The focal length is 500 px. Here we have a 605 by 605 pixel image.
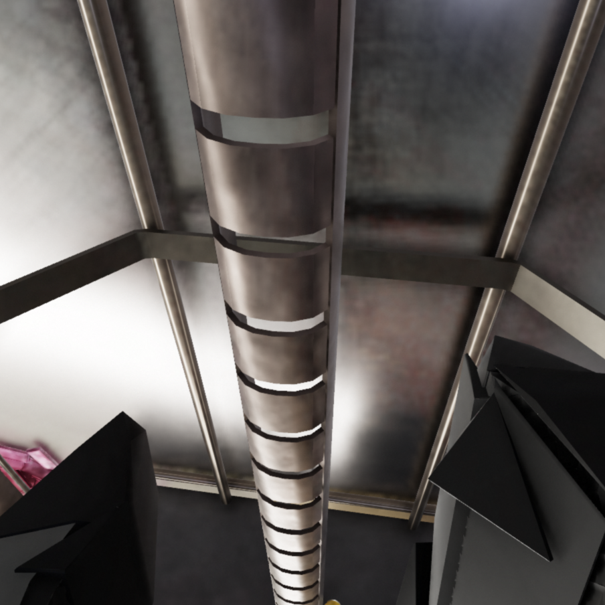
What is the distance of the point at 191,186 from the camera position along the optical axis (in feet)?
0.409

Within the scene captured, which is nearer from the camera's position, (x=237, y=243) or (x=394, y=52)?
(x=394, y=52)

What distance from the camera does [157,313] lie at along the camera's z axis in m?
0.159

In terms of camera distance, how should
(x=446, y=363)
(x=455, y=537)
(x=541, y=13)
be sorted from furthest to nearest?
(x=446, y=363)
(x=541, y=13)
(x=455, y=537)

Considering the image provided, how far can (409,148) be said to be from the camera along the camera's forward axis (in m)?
0.109

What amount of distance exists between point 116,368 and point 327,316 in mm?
143

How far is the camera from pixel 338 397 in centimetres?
17.5

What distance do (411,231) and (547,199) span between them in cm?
3.1

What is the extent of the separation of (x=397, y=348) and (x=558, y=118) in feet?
0.265

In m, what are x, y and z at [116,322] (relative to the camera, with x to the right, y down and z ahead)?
(-0.062, 0.007, 0.165)

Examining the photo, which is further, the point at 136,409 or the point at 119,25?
the point at 136,409

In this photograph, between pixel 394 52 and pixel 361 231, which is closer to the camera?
pixel 394 52

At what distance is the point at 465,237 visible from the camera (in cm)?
12.2

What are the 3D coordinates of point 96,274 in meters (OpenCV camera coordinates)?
(-0.049, -0.007, 0.120)

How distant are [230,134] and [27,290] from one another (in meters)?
0.057

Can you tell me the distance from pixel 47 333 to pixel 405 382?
0.411 feet

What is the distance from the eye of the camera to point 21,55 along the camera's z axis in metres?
0.109

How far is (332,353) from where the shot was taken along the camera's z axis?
0.069 metres

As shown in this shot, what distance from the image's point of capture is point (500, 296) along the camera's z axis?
0.121 metres

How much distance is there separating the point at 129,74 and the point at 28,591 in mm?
98

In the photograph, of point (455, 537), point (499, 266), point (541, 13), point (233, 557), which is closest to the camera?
point (455, 537)

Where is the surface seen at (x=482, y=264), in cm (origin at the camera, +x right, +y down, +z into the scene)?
(4.1, -0.9, 11.3)

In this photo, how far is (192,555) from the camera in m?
0.211
